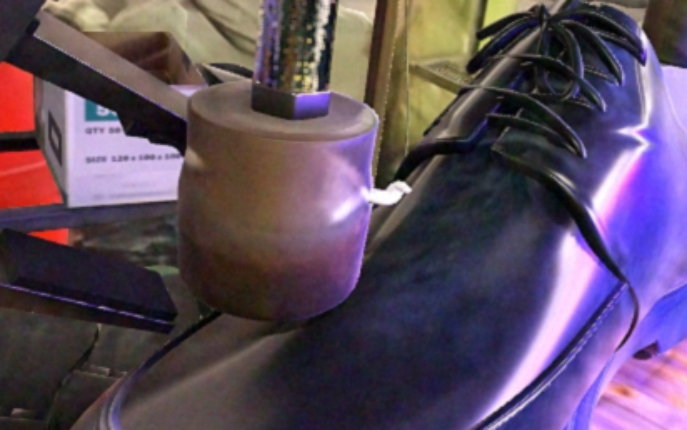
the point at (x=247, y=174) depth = 14.8 centimetres
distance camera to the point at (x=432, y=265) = 17.7 centimetres
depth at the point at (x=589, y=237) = 18.4 centimetres
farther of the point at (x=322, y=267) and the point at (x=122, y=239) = the point at (x=122, y=239)
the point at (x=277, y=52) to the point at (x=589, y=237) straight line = 9.2 centimetres
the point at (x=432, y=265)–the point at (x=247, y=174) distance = 5.3 centimetres
